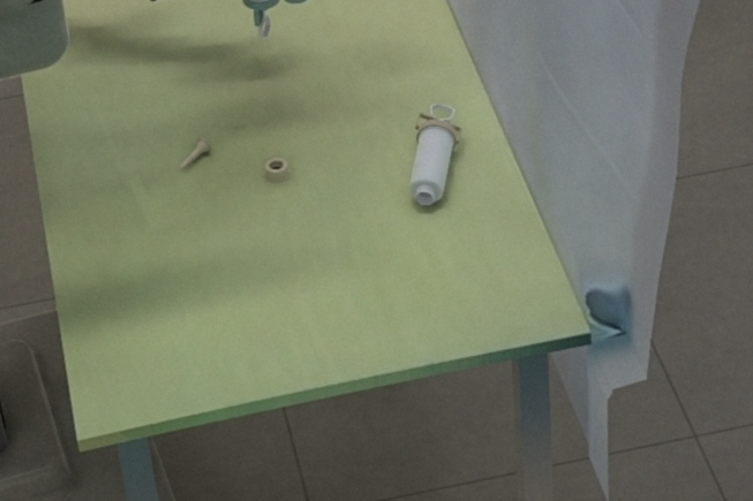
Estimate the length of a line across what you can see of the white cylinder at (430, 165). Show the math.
True size ≈ 4.2 cm
Endpoints: (414, 162), (447, 168)
Size in pixels = √((447 − 414)² + (168 − 162)²) = 34 px
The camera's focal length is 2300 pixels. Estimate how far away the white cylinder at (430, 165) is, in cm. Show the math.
Distance = focal length × true size / size in pixels = 2300 × 4.2 / 34 = 284.1 cm
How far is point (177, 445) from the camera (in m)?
3.59
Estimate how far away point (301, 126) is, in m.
3.01
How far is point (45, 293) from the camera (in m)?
3.91
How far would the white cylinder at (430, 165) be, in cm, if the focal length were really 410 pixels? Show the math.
Distance = focal length × true size / size in pixels = 410 × 4.2 / 34 = 50.6 cm
